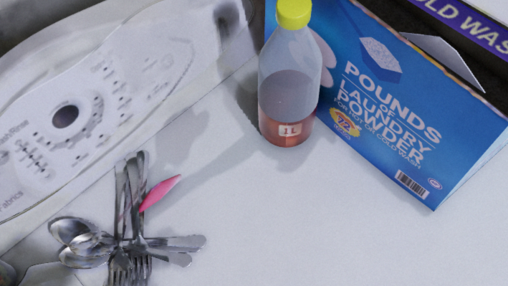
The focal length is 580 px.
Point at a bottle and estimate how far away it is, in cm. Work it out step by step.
Location: (285, 101)
Edges: (258, 85), (319, 86)
Apparent span = √((319 - 258)² + (86 - 85)²) = 61 px
Real span ≈ 6.5 cm
Depth = focal length × real span / apparent span = 580 × 6.5 / 61 = 61.8 cm
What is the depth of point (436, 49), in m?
0.49
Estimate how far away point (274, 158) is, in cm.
72.5
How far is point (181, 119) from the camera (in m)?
0.76
